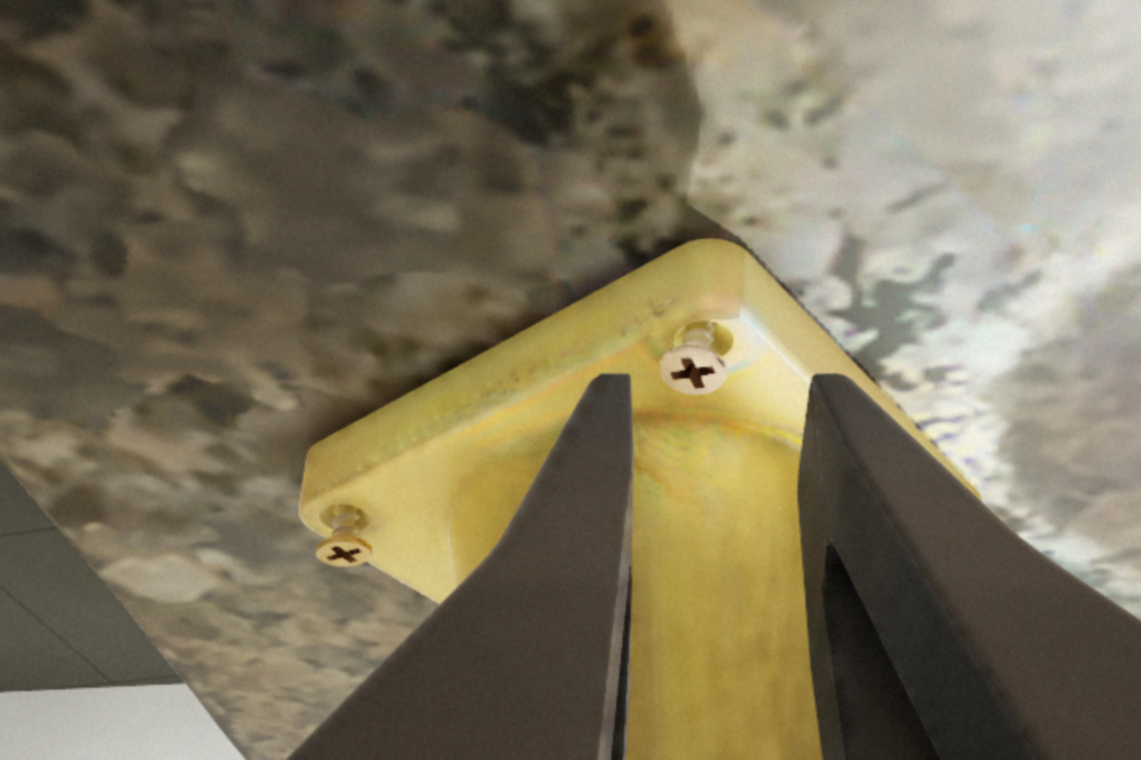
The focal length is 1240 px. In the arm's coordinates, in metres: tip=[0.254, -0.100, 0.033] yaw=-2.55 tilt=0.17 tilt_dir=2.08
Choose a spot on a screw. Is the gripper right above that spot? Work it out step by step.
Screw: pixel (706, 372)
Spot straight below the gripper: (713, 359)
Gap right in the picture ~ 0.000 m
Gap up in the picture ~ -0.002 m
Picture right, in the arm's axes = (cos(yaw), sin(yaw)) = (cos(-2.55), sin(-2.55)) = (-0.830, -0.558)
Picture up, in the arm's axes = (-sin(yaw), cos(yaw)) = (0.558, -0.830)
Move = gap right * picture right + gap up * picture up = 0.000 * (-0.830, -0.558) + (-0.002) * (0.558, -0.830) = (-0.001, 0.002) m
Goal = tip + move = (0.254, -0.100) + (-0.001, 0.002) = (0.253, -0.098) m
Length of the move = sqrt((-0.001)**2 + 0.002**2) = 0.002 m
Lined up (within 0.02 m)? 0.002 < 0.02, so yes
